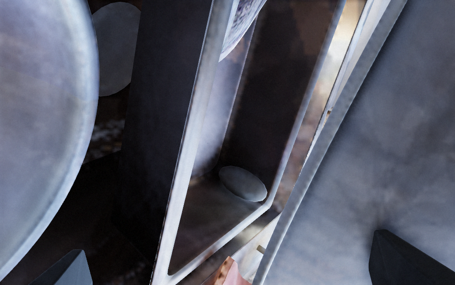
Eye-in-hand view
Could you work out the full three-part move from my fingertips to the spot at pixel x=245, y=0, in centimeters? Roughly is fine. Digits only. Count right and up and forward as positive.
+2, +2, +25
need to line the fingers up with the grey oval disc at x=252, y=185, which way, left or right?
right
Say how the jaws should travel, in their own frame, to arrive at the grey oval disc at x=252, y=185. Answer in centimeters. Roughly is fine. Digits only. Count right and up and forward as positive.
+4, -22, +35
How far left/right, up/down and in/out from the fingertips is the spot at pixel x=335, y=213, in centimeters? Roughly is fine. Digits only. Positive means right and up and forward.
+3, +1, +1
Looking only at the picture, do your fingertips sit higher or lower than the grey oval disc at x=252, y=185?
lower
